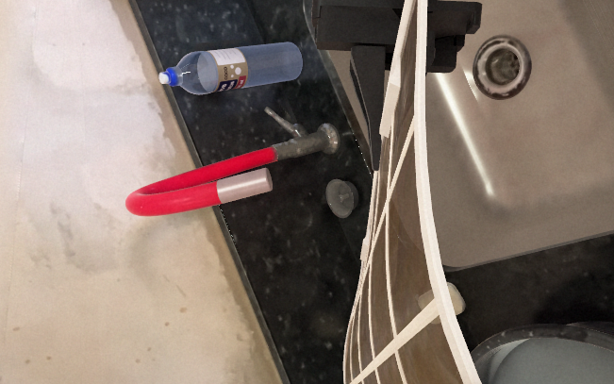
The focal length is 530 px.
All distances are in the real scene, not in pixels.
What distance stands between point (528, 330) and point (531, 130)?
1.214 ft

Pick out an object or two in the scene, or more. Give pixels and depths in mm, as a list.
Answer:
- red gooseneck tap [303, 145]: 775 mm
- grey drain strainer [341, 192]: 826 mm
- clear plastic bottle [224, 62]: 736 mm

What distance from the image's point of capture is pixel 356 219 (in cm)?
82.4

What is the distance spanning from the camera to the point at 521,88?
794mm

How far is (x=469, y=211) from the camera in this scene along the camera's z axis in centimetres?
84.5

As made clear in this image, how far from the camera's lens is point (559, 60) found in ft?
2.421

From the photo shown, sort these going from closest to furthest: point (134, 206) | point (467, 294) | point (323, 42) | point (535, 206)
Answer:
1. point (323, 42)
2. point (134, 206)
3. point (467, 294)
4. point (535, 206)

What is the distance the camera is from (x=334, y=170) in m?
0.835

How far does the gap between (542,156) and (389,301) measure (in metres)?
0.642

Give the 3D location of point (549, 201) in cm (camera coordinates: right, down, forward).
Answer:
(35.7, 1.4, 78.3)

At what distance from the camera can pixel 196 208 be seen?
0.492m

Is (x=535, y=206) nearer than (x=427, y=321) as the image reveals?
No

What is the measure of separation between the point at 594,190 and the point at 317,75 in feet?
1.388

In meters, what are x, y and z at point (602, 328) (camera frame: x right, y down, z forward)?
(0.292, 0.135, 0.525)

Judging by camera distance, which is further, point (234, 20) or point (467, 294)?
point (234, 20)

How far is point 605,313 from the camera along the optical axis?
562mm

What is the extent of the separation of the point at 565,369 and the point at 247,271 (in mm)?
409

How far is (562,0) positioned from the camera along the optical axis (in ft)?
2.330
